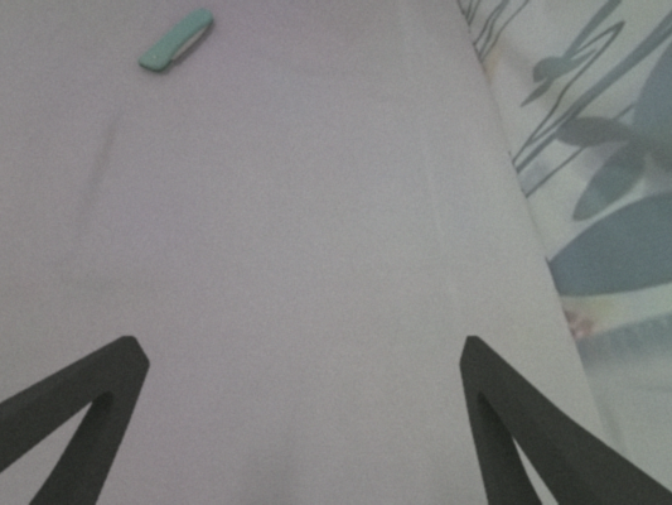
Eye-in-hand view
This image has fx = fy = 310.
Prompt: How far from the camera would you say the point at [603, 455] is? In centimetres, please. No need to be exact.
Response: Depth: 5 cm.

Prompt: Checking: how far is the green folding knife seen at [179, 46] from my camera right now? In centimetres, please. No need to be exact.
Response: Estimated at 32 cm.

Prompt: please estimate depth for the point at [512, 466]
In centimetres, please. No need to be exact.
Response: Estimated at 7 cm.

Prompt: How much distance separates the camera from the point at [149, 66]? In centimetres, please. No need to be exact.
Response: I'd say 30 cm.

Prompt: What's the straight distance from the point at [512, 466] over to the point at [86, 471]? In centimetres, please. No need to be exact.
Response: Straight line: 11 cm.

